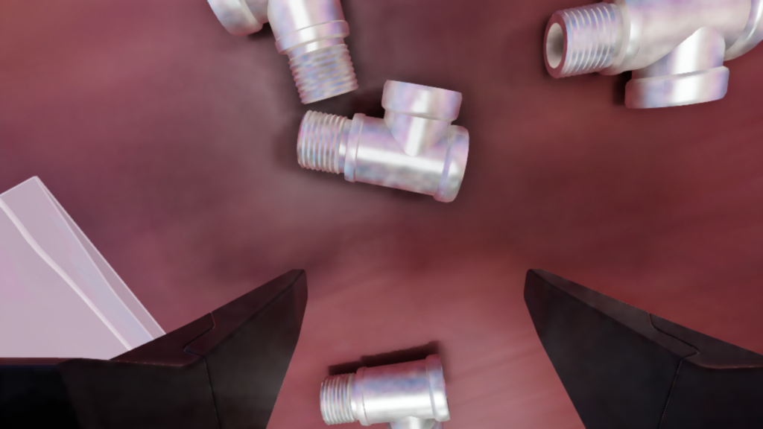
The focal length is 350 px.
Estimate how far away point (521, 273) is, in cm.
14.7
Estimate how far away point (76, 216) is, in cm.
13.8
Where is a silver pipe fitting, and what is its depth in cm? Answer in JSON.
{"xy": [411, 402], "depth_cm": 14.0}
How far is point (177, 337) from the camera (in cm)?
6.4
